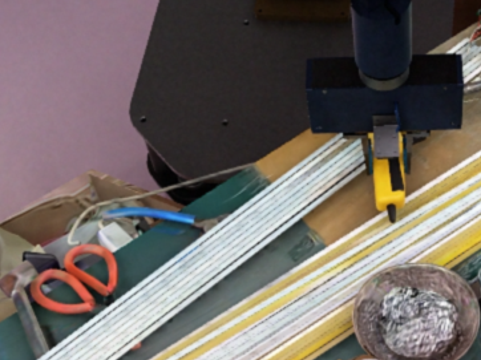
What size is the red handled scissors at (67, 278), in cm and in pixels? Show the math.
Real size ≈ 9.3 cm
Edge pixels: (36, 277), (118, 280)
Size in the image = √((118 - 36)² + (280 - 277)²) = 82 px
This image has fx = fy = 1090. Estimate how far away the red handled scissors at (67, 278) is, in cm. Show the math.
Distance from the camera = focal length · real size / size in the image = 1090 · 9.3 / 82 = 123.6 cm
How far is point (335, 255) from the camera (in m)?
1.215
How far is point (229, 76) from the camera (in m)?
1.873
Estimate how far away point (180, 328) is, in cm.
118.3
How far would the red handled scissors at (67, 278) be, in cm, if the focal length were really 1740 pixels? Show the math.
Distance from the camera = focal length · real size / size in the image = 1740 · 9.3 / 82 = 197.3 cm
